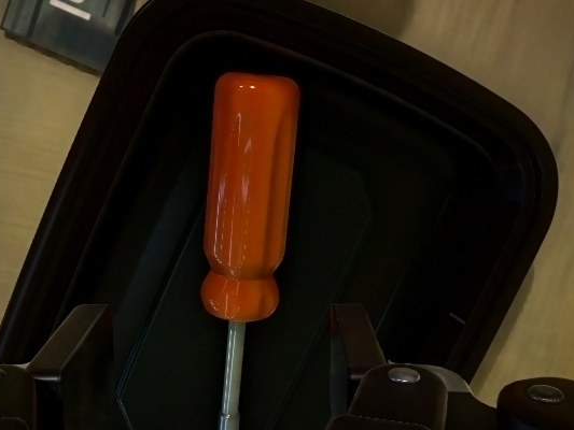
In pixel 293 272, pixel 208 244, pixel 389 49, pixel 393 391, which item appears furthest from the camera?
pixel 293 272

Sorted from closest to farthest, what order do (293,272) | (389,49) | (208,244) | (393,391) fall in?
(393,391)
(389,49)
(208,244)
(293,272)

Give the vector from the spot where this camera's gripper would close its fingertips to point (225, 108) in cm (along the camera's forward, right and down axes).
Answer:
(8.4, -0.7, -6.3)

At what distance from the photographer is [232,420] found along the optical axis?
0.26 metres

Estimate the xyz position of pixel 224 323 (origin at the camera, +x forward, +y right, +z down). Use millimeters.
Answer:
(273, -25, 42)

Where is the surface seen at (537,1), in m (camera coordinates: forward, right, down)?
(0.256, 0.091, -0.078)

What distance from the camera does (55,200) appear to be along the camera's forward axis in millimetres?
218

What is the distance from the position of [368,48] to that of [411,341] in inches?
4.34

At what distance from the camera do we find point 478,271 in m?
0.24

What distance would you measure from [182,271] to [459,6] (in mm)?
142

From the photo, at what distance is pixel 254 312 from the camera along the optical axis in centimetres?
24.4

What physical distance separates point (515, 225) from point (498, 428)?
14.7 cm

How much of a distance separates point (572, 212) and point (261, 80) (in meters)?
0.14

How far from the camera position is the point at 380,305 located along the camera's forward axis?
277 millimetres

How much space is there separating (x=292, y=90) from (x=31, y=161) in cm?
12.9

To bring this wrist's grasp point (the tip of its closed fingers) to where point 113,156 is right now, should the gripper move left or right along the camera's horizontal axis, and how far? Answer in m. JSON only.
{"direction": "left", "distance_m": 0.043}

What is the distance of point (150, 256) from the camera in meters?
0.27

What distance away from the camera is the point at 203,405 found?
28.0 centimetres

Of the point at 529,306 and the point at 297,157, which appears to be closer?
the point at 297,157

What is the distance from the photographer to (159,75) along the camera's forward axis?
0.730ft

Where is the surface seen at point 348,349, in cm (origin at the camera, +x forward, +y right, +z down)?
(11.5, 1.0, 2.2)

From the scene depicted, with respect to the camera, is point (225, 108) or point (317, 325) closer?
point (225, 108)

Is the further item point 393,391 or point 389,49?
point 389,49

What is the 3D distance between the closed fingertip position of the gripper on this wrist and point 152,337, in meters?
0.13

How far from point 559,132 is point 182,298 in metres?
0.16

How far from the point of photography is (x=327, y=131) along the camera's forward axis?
0.26 m

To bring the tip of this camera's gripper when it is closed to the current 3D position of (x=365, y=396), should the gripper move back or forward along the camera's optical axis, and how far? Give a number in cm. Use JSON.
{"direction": "back", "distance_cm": 5.4}
